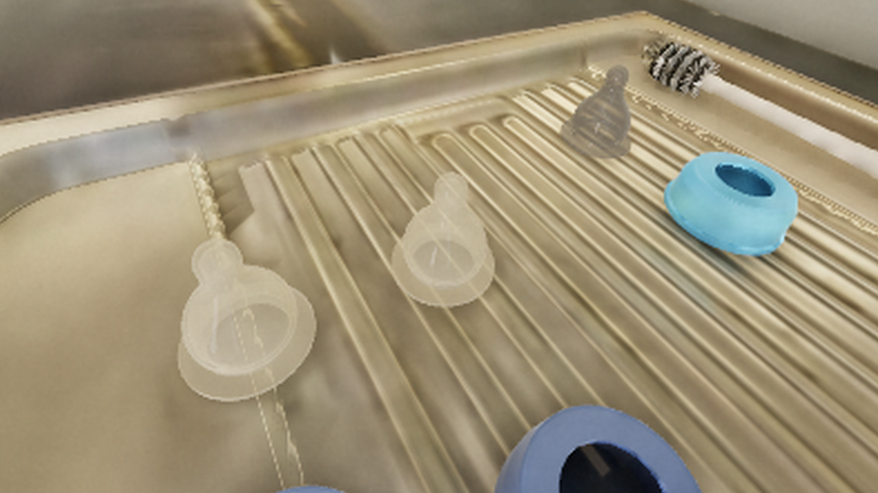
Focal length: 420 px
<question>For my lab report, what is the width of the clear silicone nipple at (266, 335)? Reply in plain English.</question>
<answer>It measures about 0.036 metres.</answer>
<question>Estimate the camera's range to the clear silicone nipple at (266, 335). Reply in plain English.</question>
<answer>0.112 metres, roughly.</answer>
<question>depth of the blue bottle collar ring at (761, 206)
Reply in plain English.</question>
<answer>Depth: 0.165 metres.</answer>
